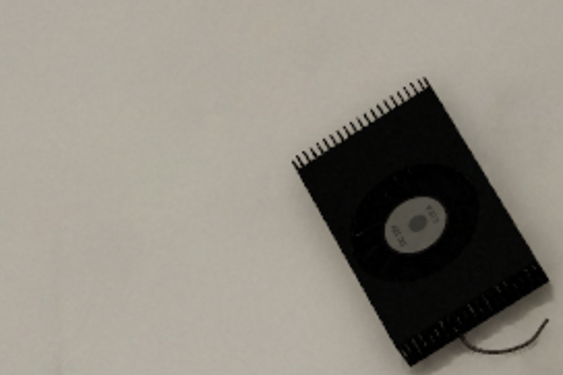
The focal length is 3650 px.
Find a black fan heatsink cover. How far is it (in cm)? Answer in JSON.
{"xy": [446, 210], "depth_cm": 123.8}
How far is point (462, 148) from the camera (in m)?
1.25
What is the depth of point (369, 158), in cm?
126.1
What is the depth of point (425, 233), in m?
1.24
